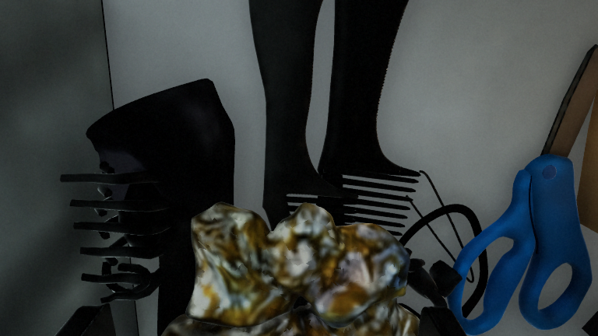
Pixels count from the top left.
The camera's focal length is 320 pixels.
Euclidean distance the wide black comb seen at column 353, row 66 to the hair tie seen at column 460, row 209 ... 7.9 cm
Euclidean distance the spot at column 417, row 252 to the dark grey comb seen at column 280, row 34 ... 12.1 cm
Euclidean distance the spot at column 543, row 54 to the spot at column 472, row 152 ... 4.7 cm
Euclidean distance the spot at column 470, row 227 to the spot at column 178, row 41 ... 16.0 cm
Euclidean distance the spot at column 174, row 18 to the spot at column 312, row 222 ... 10.7 cm
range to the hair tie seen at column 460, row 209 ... 14.3 cm
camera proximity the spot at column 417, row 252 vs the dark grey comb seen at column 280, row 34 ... the dark grey comb seen at column 280, row 34
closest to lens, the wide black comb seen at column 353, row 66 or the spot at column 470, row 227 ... the wide black comb seen at column 353, row 66
